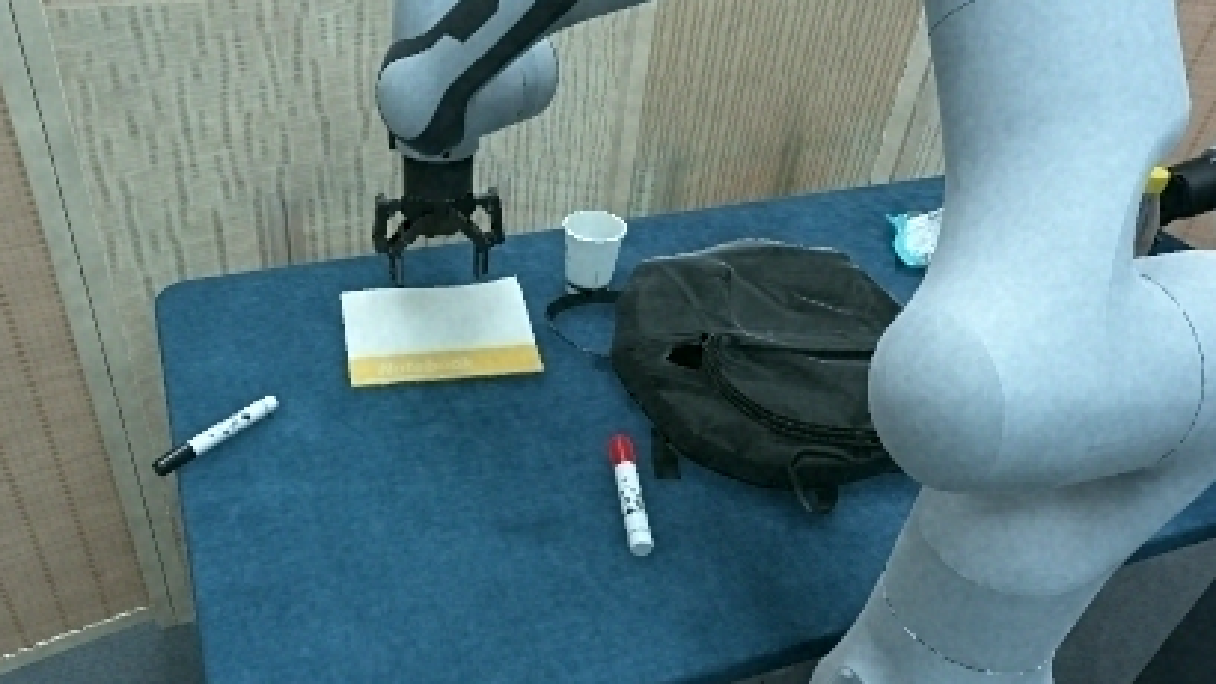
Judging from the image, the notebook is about 0.210 metres long.
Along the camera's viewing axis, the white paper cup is 1.139 metres out.
